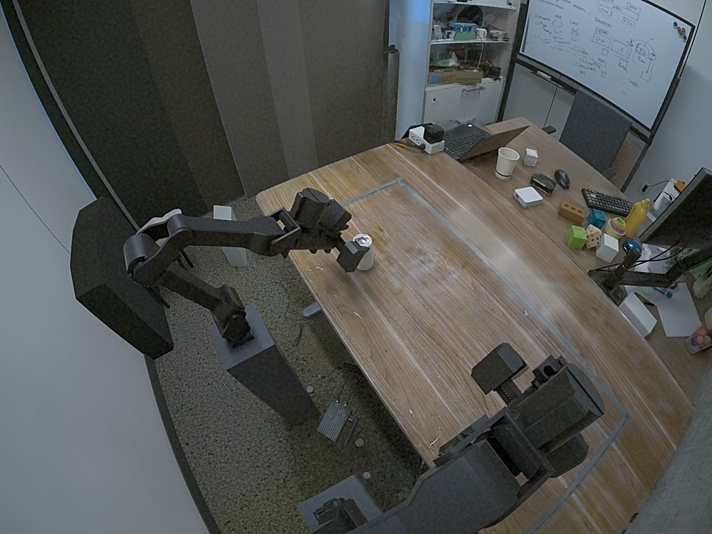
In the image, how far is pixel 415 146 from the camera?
4.028 ft

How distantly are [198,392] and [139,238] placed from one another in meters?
1.367

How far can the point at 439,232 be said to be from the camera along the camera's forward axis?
0.970 meters

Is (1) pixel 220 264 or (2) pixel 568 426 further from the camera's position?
(1) pixel 220 264

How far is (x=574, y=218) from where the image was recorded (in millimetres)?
1050

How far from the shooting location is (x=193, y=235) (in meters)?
0.492

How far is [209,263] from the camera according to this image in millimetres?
2031

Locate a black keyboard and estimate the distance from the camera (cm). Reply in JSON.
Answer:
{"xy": [604, 205], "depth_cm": 108.7}

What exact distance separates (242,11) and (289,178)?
1329 millimetres

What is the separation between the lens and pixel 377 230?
0.981 m

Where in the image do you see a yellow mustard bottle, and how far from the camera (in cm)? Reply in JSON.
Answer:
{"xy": [631, 226], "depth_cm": 97.7}

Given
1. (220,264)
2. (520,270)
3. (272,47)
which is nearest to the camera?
(520,270)

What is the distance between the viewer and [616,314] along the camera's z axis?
2.523ft

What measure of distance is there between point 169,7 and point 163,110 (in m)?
0.628

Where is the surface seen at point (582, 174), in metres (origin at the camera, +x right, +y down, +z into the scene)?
(1.056, -0.432, 1.244)

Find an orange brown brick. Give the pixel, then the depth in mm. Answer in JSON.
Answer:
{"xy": [578, 213], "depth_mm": 1037}

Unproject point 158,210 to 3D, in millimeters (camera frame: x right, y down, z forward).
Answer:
(-1397, -400, 2023)

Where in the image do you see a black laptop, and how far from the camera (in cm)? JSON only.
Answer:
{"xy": [474, 138], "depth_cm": 135.2}

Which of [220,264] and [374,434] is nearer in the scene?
[374,434]

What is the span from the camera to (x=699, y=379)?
640 mm

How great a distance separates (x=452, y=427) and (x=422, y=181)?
0.807 meters
